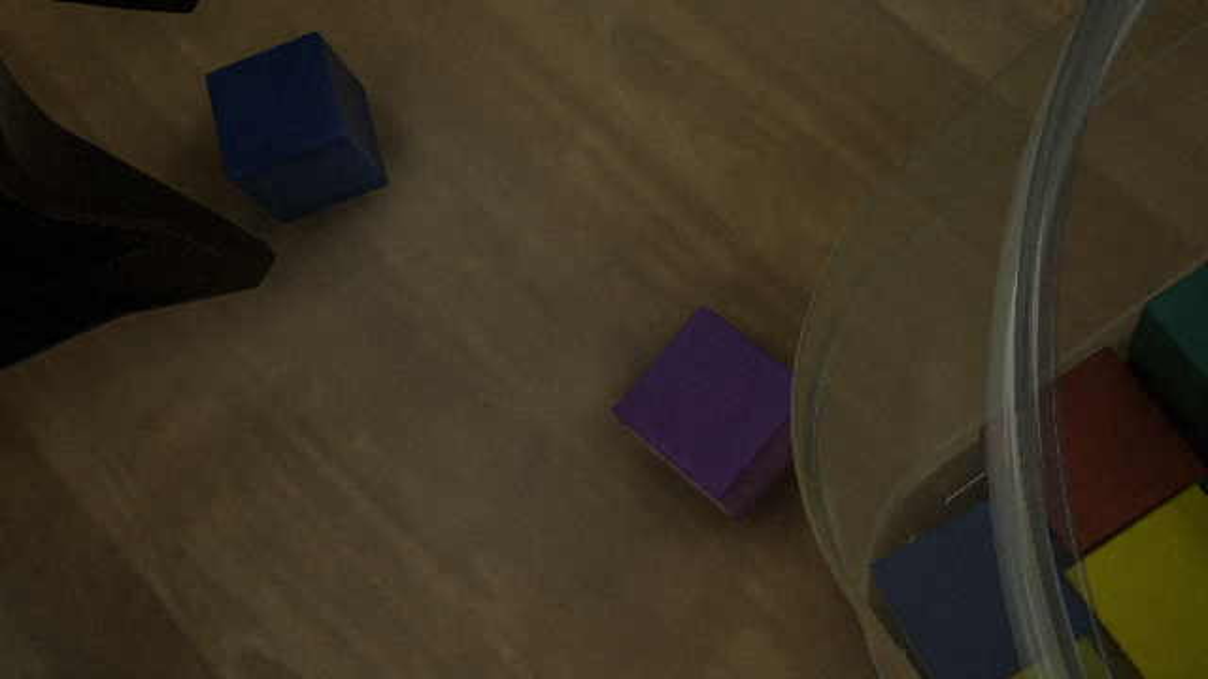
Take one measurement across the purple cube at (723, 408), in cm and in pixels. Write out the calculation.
Actual span: about 2.6 cm
Edges: (673, 469), (768, 354)
Apparent span = sqrt((768 - 673)^2 + (469 - 354)^2) = 149 px
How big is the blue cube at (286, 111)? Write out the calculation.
Actual span: about 3.5 cm
Edges: (264, 51), (323, 208)
Apparent span = sqrt((323 - 264)^2 + (208 - 51)^2) = 168 px
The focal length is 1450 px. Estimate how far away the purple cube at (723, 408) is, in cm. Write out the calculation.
Distance from the camera = focal length * actual span / apparent span = 1450 * 2.6 / 149 = 25.3 cm
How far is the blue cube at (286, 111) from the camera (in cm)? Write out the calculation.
Distance from the camera = focal length * actual span / apparent span = 1450 * 3.5 / 168 = 30.2 cm
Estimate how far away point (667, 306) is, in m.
0.287
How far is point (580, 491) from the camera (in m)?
0.281
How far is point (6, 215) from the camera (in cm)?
22.6
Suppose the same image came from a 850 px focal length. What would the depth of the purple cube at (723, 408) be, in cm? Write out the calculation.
Distance from the camera = focal length * actual span / apparent span = 850 * 2.6 / 149 = 14.8 cm
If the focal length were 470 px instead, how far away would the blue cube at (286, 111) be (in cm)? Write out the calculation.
Distance from the camera = focal length * actual span / apparent span = 470 * 3.5 / 168 = 9.8 cm
